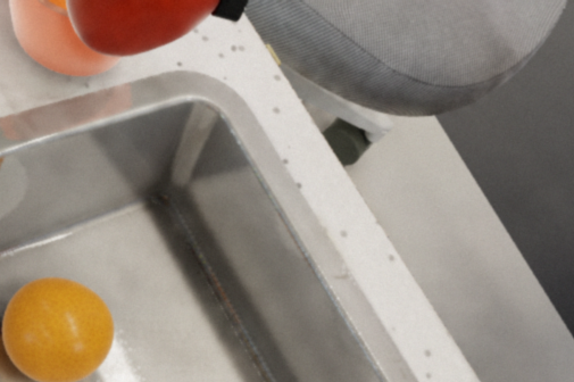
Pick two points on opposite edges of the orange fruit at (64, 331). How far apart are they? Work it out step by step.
Real size ≈ 4.1 cm
Edges: (2, 331), (113, 331)
Size in the image = 113 - 2 = 111 px
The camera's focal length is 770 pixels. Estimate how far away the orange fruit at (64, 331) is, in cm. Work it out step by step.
Depth = focal length · real size / size in the image = 770 · 4.1 / 111 = 28.4 cm
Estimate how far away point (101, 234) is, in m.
0.349
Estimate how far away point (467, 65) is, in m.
0.567
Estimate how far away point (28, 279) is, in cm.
32.8
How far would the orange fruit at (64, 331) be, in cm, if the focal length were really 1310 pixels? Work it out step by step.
Depth = focal length · real size / size in the image = 1310 · 4.1 / 111 = 48.4 cm
